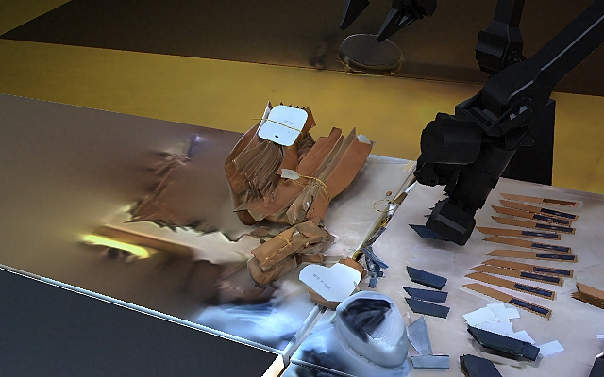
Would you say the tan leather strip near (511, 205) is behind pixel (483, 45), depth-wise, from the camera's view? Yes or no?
no
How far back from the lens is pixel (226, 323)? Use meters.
1.18 meters
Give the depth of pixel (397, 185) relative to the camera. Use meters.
1.44 meters
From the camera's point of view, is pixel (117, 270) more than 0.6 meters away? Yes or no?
yes
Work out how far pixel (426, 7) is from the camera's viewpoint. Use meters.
1.28 meters
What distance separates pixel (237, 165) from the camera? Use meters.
1.38 meters
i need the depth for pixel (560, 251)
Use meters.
1.22 meters
